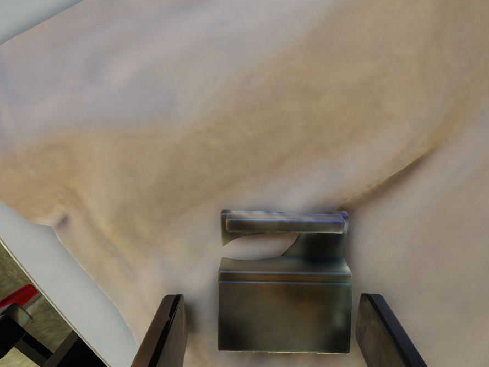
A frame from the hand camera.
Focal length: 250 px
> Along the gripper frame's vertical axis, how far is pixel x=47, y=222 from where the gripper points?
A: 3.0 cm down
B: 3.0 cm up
B
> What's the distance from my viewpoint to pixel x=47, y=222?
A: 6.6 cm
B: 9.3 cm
B
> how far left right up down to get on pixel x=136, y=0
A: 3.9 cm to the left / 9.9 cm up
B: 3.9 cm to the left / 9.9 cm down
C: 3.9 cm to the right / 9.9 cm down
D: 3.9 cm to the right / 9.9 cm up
A
